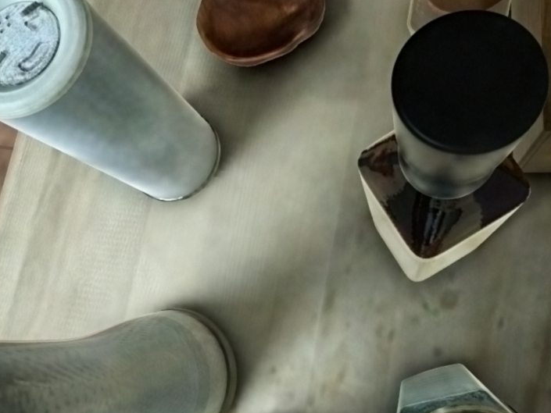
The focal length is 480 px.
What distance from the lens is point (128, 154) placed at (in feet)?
0.65

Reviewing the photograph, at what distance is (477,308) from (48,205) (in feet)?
0.76

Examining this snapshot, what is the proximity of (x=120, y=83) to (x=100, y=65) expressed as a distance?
12mm

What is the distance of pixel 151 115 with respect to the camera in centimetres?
19.5

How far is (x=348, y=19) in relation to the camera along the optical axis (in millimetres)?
258

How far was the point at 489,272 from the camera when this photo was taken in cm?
21.1

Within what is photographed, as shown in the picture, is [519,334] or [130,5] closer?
[519,334]

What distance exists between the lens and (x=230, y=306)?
0.783 ft

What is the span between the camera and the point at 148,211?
0.26 m

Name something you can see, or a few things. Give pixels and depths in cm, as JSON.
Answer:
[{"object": "tall cylindrical shaker", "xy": [103, 94], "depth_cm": 16.9}, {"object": "dark bottle", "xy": [434, 229], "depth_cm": 12.5}]

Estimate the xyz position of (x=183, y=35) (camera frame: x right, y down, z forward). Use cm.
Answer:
(-5.1, -9.6, 28.2)

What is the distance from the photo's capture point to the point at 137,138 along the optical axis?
0.640ft

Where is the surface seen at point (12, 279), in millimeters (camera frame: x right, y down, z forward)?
(-142, 41, 274)

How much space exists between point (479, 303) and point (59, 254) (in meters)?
0.22

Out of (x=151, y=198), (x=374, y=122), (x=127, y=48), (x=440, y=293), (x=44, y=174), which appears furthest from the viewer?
(x=44, y=174)

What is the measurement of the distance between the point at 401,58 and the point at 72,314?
232 mm

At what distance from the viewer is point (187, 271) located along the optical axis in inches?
9.79

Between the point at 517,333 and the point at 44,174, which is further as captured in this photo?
the point at 44,174
